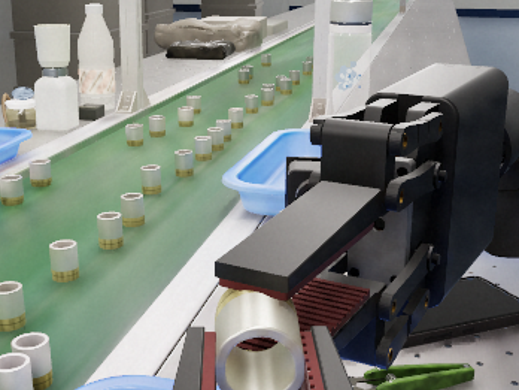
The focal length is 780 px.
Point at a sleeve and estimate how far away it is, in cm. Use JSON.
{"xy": [285, 378], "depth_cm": 20.1}
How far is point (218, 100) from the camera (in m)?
1.558
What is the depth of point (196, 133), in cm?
125.0
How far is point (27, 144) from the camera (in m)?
1.131
